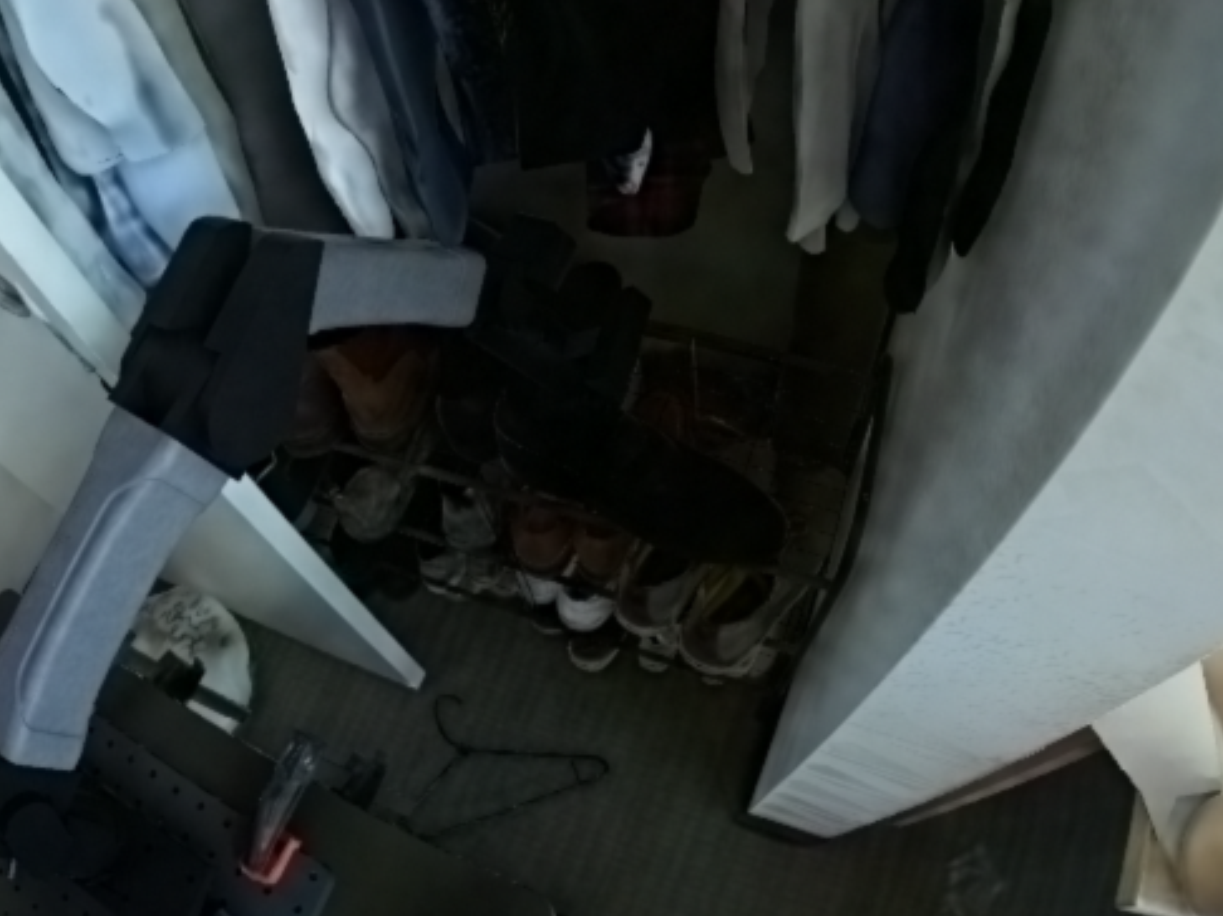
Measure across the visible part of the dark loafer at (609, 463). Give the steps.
Physical span ≈ 31.2 cm
Endpoints: (496, 409), (784, 548)
Span in the image = √((784 - 496)² + (548 - 409)²) = 320 px
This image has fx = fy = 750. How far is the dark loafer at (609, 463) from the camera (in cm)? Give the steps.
Distance from the camera = focal length × physical span / span in the image = 750 × 31.2 / 320 = 73.1 cm
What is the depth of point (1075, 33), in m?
0.202
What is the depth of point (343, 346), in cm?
72.2
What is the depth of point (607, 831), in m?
1.127
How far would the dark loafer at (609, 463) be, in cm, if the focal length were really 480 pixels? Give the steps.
Distance from the camera = focal length × physical span / span in the image = 480 × 31.2 / 320 = 46.8 cm
